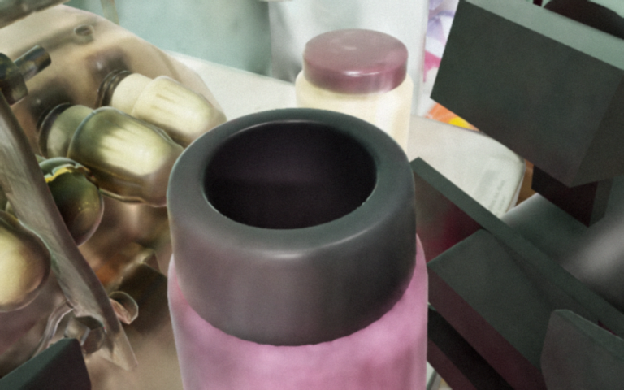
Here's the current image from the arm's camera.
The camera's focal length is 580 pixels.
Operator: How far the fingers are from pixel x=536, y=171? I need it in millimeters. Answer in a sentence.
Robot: Distance from the claw tips to pixel x=536, y=171 is estimated at 88 millimeters.
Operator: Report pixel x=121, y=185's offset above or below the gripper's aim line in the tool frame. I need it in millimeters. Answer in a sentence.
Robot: The gripper's vertical error to pixel x=121, y=185, expressed in its own frame, is 12 millimeters down.
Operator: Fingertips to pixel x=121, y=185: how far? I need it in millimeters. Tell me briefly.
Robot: Distance from the fingertips to pixel x=121, y=185: 111 millimeters.
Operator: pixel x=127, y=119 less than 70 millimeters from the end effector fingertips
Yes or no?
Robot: No.
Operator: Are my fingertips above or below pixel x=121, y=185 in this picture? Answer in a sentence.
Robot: The fingertips appear below pixel x=121, y=185 in the picture.
